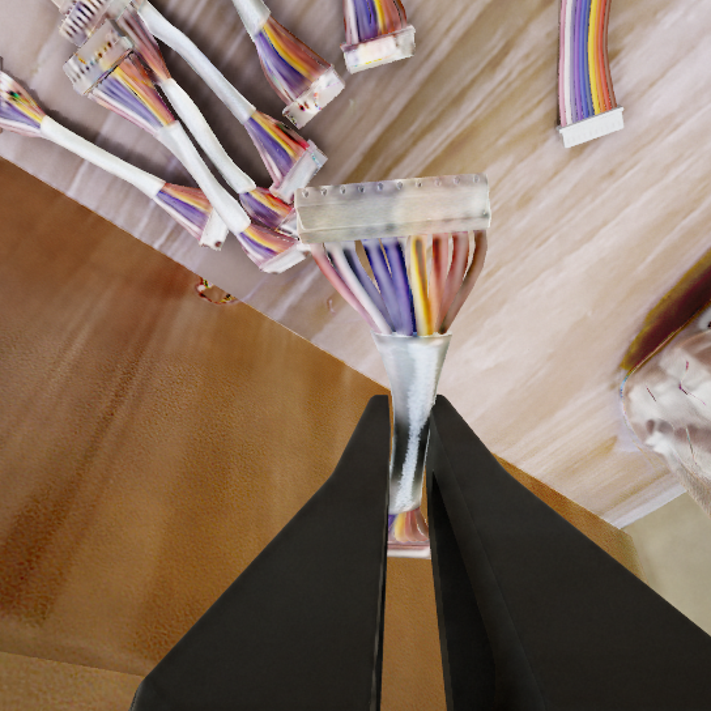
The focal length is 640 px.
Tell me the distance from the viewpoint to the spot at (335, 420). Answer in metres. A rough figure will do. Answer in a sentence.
The spot at (335, 420) lies at roughly 0.28 m from the camera.

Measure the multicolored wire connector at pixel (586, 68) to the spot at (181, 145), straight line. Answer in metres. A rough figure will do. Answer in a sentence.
The distance from the multicolored wire connector at pixel (586, 68) to the spot at (181, 145) is 0.14 m.

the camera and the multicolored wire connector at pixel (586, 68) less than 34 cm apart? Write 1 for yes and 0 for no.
1

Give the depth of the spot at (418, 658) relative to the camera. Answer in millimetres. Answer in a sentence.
The spot at (418, 658) appears at a camera distance of 223 mm.

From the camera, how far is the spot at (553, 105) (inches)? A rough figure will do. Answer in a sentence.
The spot at (553, 105) appears at a camera distance of 9 in.

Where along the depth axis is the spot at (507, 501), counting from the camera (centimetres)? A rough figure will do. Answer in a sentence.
From the lens, the spot at (507, 501) is about 8 cm away.

